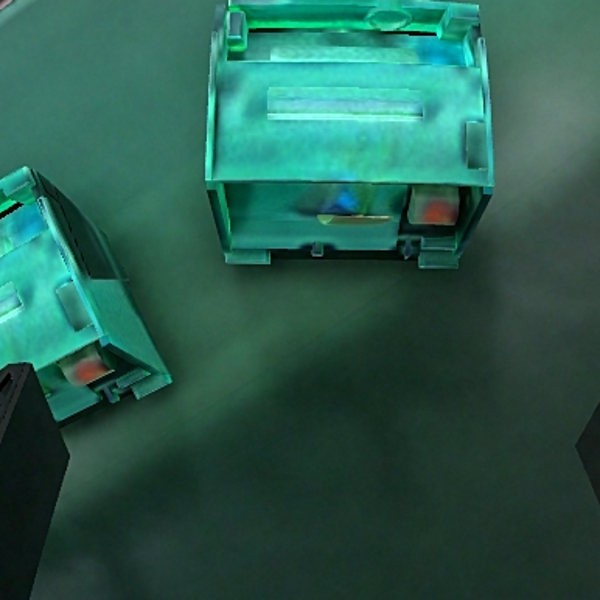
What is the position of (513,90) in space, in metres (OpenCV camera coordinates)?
(0.075, -0.071, 0.184)

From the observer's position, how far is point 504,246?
185 millimetres

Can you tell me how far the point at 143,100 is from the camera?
0.607 ft

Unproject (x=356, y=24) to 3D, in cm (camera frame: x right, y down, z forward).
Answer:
(1.7, -7.8, 15.2)

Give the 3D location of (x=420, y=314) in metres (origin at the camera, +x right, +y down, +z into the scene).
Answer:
(0.039, 0.005, 0.186)

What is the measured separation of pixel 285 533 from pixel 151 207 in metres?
0.12

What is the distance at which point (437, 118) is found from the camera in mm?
139

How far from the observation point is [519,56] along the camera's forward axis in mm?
183

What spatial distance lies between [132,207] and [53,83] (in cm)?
5.7

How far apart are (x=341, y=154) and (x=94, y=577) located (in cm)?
16.9

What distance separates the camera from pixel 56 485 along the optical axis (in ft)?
0.33

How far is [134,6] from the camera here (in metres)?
0.18

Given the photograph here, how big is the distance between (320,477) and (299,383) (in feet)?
0.11

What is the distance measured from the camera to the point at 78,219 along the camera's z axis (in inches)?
6.30

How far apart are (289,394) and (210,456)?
1.33 inches

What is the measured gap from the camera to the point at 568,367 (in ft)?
0.61

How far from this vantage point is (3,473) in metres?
0.08

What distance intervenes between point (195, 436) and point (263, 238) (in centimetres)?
7.0
